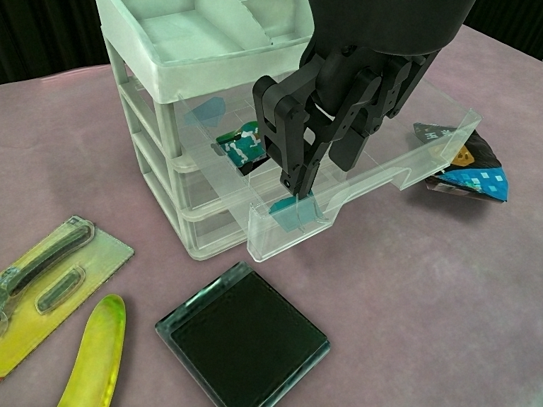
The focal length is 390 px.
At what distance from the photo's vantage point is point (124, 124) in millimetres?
575

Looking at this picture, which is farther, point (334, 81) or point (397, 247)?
point (397, 247)

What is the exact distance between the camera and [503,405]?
325 millimetres

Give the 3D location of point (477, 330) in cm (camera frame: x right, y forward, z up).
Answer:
(19.4, 37.1, -11.9)

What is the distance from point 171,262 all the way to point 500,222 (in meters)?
0.381

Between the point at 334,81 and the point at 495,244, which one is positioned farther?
the point at 495,244

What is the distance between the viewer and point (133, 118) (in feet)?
1.431

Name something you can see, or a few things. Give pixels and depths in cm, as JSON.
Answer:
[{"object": "yellow razor package", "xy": [28, 316], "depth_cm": 36.3}, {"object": "yellow banana", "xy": [97, 336], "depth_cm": 32.2}]

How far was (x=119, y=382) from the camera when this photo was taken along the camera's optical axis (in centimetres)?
32.8

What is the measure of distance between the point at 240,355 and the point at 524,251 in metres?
0.333

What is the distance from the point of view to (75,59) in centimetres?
94.1

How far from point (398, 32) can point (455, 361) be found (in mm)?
302

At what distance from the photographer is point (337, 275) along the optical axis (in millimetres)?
408

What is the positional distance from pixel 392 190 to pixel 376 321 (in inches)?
7.33

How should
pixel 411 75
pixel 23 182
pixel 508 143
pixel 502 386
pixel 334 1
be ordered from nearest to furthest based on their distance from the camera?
1. pixel 334 1
2. pixel 411 75
3. pixel 502 386
4. pixel 23 182
5. pixel 508 143

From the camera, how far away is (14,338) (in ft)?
1.146

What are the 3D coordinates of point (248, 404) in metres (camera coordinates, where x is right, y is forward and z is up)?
(-0.018, 0.307, -0.156)

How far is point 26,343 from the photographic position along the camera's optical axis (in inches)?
13.63
